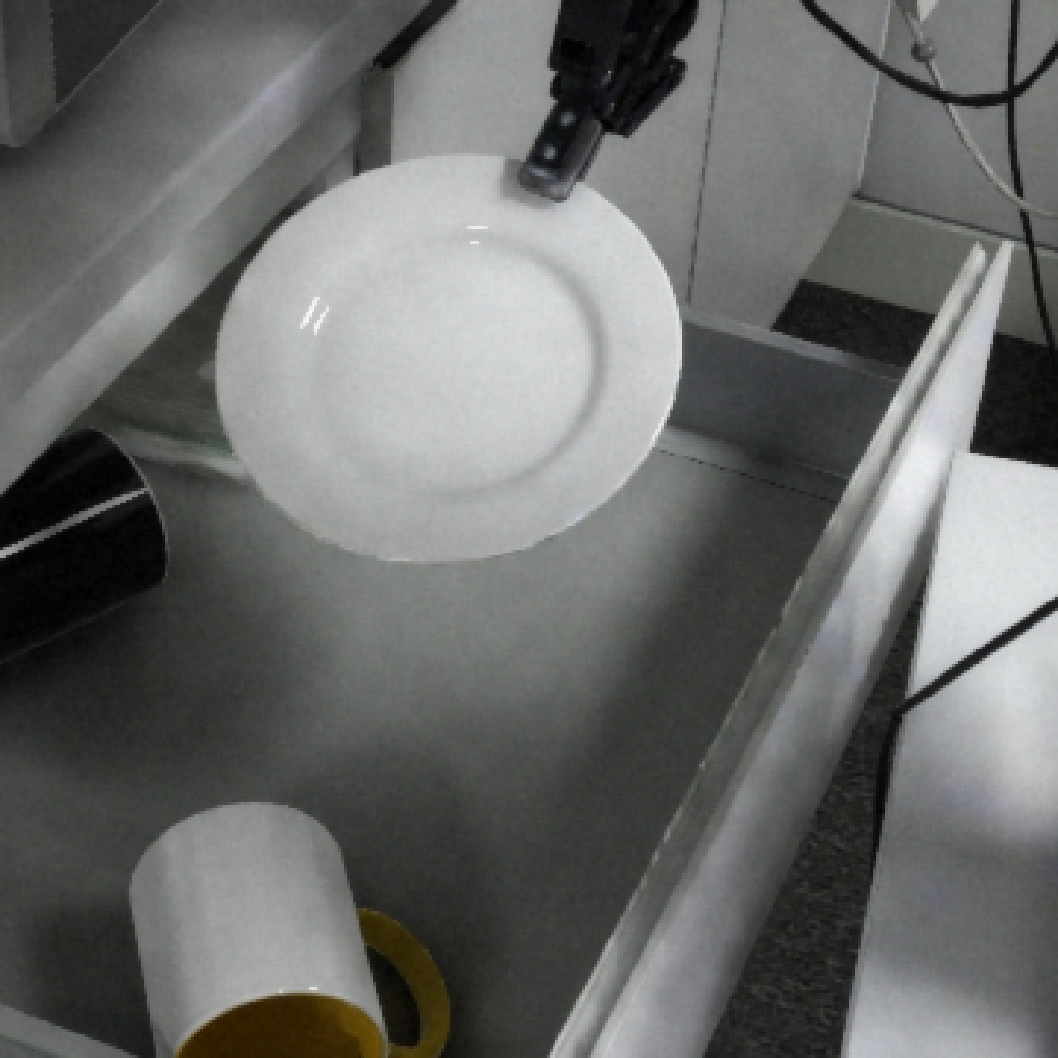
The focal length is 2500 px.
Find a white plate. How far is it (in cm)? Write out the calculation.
Position in the image: (392, 389)
Edges: (215, 358), (681, 358)
Size in pixels = 681 - 215 = 466 px
Physical size ~ 18.8 cm
Depth = focal length * physical size / size in pixels = 2500 * 18.8 / 466 = 100.9 cm
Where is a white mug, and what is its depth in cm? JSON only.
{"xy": [298, 980], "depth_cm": 87.3}
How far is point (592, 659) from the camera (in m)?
1.139
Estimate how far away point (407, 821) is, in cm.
105.1
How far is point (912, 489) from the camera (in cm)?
110.4
